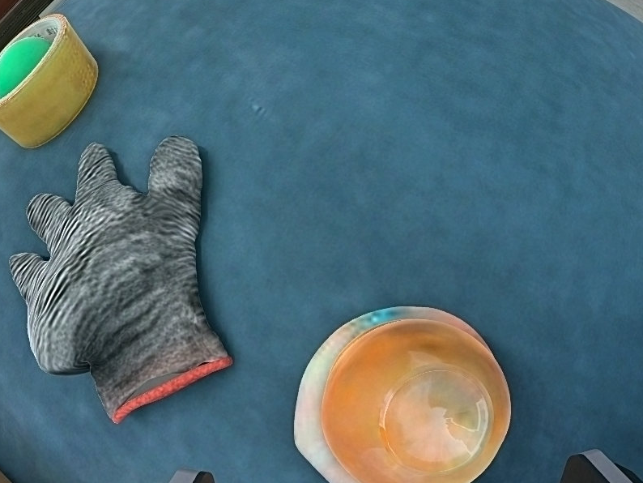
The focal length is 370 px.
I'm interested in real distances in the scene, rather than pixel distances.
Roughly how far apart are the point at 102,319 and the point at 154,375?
0.034 meters

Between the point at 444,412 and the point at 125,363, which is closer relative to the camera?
the point at 444,412

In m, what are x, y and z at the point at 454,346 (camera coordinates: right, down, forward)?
(0.043, 0.034, 0.109)

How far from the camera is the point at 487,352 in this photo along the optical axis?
117mm

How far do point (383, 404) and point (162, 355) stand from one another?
101mm

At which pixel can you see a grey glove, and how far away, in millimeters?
(104, 304), 136 millimeters

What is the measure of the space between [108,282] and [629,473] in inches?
7.45

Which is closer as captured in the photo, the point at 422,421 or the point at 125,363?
the point at 422,421

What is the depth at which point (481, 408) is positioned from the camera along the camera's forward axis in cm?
9.5

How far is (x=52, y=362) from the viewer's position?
11.7 centimetres

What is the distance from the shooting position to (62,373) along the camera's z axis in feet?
0.400

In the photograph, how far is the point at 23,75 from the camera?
174 mm

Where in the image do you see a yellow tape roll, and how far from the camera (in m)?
(45, 98), 0.182 m

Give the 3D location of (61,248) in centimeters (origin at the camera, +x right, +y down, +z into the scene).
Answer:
(-12.8, 0.4, 14.9)

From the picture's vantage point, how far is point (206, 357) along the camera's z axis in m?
0.152

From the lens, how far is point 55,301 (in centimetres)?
12.7

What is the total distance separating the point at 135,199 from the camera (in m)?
0.164

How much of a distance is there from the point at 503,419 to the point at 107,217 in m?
0.182

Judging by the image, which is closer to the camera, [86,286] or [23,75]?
[86,286]
